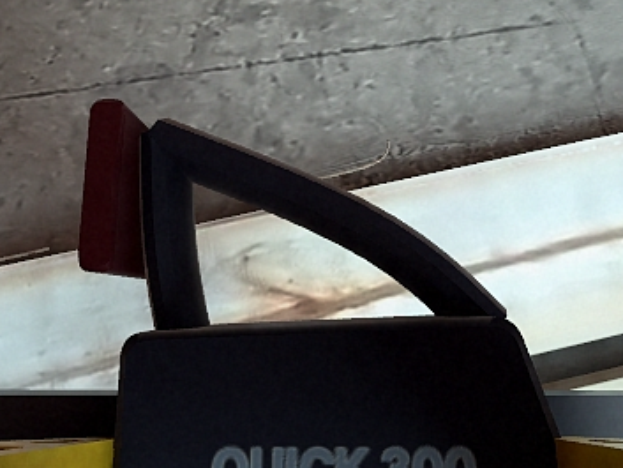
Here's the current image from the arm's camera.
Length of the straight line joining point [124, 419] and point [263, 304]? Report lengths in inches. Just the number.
4.2

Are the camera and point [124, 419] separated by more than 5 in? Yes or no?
no

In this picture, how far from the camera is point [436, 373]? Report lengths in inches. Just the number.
3.0

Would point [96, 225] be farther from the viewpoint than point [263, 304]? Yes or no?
no

